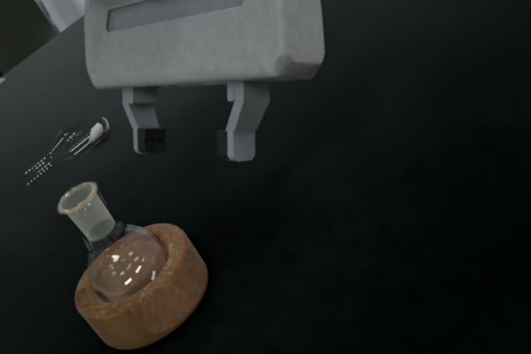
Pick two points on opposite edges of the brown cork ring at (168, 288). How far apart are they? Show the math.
Physical span ≈ 7.5 cm
Edge pixels: (92, 328), (196, 251)
Apparent span = sqrt((196 - 92)^2 + (328 - 251)^2) = 129 px
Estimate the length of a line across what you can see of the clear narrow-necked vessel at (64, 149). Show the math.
Physical span ≈ 3.0 cm
Edge pixels: (56, 135), (70, 160)
Apparent span = sqrt((70 - 56)^2 + (160 - 135)^2) = 29 px
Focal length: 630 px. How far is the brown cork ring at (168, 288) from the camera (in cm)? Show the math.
Distance from the camera = focal length * physical span / apparent span = 630 * 7.5 / 129 = 36.6 cm
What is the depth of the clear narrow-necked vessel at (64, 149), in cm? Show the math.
Distance from the camera = focal length * physical span / apparent span = 630 * 3.0 / 29 = 65.2 cm
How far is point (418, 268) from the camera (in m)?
0.32
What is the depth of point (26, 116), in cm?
89.6
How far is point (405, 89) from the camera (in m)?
0.46
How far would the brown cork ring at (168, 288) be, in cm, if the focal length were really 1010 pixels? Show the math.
Distance from the camera = focal length * physical span / apparent span = 1010 * 7.5 / 129 = 58.7 cm
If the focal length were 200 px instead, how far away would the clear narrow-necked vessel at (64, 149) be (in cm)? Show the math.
Distance from the camera = focal length * physical span / apparent span = 200 * 3.0 / 29 = 20.7 cm
